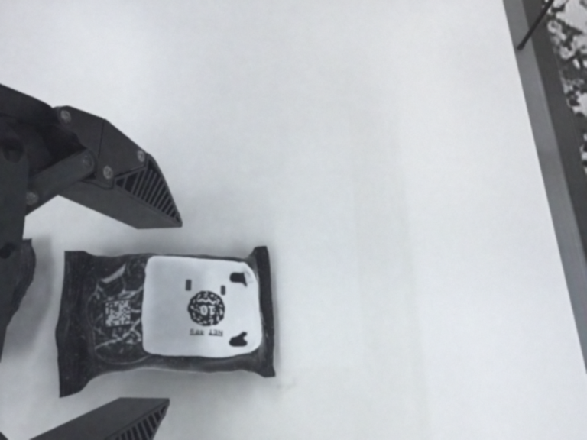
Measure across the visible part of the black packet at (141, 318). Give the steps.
Physical span ≈ 13.0 cm
Opposite edges: (56, 324), (273, 310)
Span in pixels = √((273 - 56)² + (324 - 310)²) = 217 px
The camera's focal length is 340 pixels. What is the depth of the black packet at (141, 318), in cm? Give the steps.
Distance from the camera = focal length × physical span / span in pixels = 340 × 13.0 / 217 = 20.4 cm
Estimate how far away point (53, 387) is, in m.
0.202
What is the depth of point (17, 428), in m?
0.193
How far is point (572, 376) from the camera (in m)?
0.291
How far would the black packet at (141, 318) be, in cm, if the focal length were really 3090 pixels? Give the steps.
Distance from the camera = focal length × physical span / span in pixels = 3090 × 13.0 / 217 = 185.1 cm
